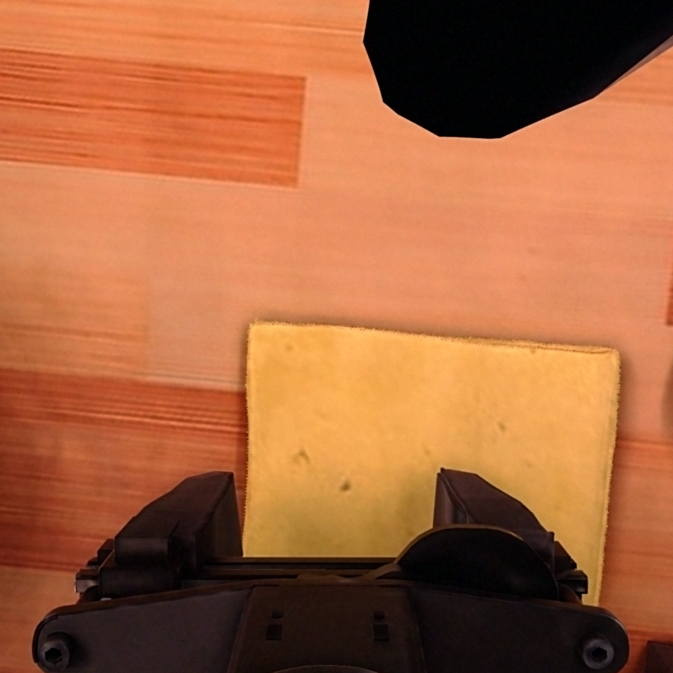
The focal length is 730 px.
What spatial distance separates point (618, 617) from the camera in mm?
220

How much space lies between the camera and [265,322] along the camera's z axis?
209 mm

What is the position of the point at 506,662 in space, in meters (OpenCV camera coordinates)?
(0.030, 0.057, 0.127)

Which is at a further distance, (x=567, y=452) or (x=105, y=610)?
(x=567, y=452)

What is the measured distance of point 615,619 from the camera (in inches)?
4.99

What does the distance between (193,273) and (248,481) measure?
62 mm

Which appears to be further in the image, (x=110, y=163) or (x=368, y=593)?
(x=110, y=163)

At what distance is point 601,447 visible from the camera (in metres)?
0.206

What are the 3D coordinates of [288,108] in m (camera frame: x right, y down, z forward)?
(-0.014, -0.064, 0.207)

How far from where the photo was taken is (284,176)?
20.9 centimetres

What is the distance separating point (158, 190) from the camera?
0.689 feet

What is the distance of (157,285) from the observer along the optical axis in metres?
0.213

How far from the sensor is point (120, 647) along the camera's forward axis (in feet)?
0.418

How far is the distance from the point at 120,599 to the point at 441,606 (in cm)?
5.6

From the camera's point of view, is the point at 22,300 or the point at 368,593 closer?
the point at 368,593

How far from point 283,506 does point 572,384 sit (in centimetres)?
8.9

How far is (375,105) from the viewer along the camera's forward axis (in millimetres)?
206

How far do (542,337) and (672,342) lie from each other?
0.037m

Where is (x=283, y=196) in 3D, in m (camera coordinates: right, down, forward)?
(-0.015, -0.040, 0.209)

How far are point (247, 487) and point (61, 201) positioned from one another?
0.098m

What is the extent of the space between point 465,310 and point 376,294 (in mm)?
26
